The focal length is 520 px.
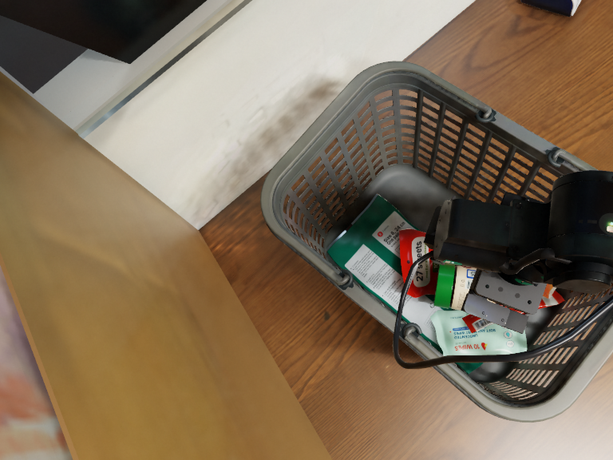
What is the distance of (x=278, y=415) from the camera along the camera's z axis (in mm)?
694

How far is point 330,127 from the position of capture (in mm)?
708

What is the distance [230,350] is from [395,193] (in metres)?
0.415

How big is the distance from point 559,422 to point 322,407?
0.360 meters

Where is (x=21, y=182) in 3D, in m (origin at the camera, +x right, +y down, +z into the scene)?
(-0.228, -0.038, 0.413)

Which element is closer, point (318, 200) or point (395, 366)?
point (318, 200)

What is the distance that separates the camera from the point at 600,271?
379 millimetres

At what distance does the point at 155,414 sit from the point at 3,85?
36.4 cm

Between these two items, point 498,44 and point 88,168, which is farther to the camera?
point 498,44

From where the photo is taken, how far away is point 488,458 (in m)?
0.794

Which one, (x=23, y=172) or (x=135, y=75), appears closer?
(x=23, y=172)

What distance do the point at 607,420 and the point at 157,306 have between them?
0.677m

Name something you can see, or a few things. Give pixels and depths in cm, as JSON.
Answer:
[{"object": "grey plastic basket", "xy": [417, 196], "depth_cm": 91.0}]

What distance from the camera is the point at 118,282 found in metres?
0.471

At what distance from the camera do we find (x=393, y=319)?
2.009 feet

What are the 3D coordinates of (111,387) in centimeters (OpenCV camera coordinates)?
(-13.0, 10.5, 34.5)

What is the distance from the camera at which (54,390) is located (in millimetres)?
287

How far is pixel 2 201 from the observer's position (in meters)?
0.366
